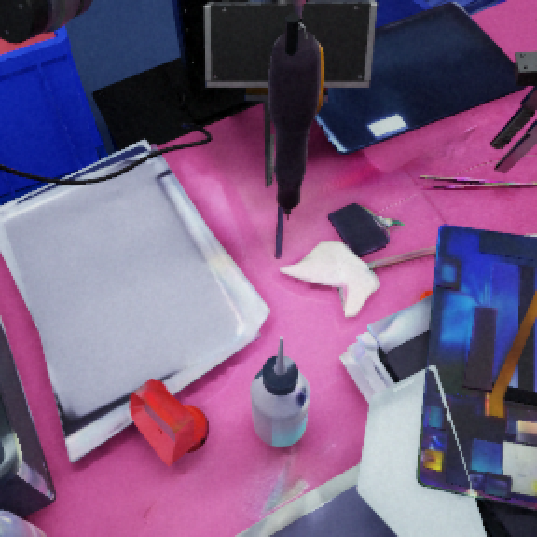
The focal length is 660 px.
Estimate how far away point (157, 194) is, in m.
0.743
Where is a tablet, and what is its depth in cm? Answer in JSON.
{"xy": [500, 329], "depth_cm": 56.3}
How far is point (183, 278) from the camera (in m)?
0.685
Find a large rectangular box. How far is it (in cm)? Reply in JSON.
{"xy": [8, 481], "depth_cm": 51.6}
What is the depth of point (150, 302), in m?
0.675
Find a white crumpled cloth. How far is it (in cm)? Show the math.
Location: (355, 288)
Edge pixels: (307, 254), (368, 296)
Size in the image = sqrt((368 - 307)^2 + (296 - 254)^2) = 74 px
Actual size: about 7.8 cm
Distance = focal length * actual size / size in the image = 660 * 7.8 / 74 = 69.6 cm
